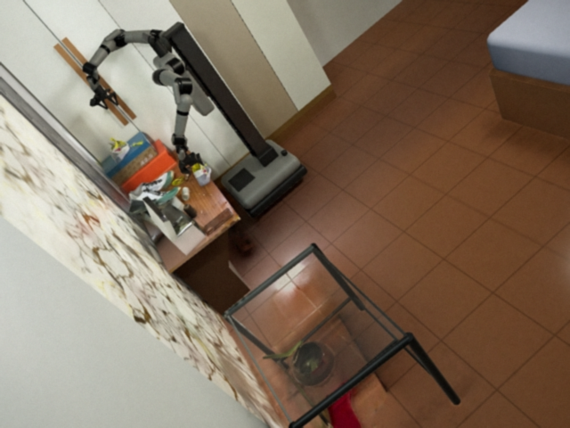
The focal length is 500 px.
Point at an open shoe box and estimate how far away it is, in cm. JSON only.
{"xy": [169, 211], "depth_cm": 274.0}
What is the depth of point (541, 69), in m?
2.295
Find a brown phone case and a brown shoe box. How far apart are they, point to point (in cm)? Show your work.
Brown phone case: at (220, 219), depth ≈ 255.4 cm
Brown shoe box: at (148, 153), depth ≈ 316.7 cm
Gap across the image ≈ 67.4 cm
Depth gap = 316.7 - 255.4 = 61.3 cm
Straight-line distance = sqrt(gap across the image^2 + depth gap^2) = sqrt(67.4^2 + 61.3^2) = 91.1 cm
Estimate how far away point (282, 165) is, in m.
3.255
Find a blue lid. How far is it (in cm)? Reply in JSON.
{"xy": [112, 170], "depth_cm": 311.2}
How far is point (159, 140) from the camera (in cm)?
334.4
